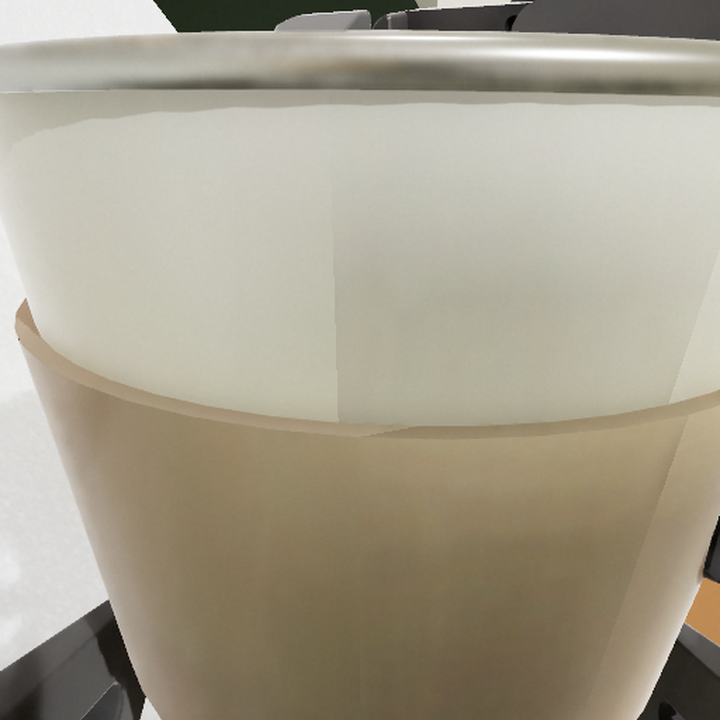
The actual distance between the surface at (x=224, y=3) and the surface at (x=518, y=464) is close to 1.589 m.
In the real scene, the surface at (x=536, y=553) and the surface at (x=708, y=59) are separated by 0.029 m, point to point.
The 3D distance between the surface at (x=253, y=329) and the surface at (x=62, y=428) comes to 0.022 m.
When the surface at (x=62, y=428) and the surface at (x=708, y=59) are compared by distance to the camera, the closer is the surface at (x=708, y=59).
Given the surface at (x=536, y=553) and the surface at (x=224, y=3), the farther one from the lens is the surface at (x=224, y=3).
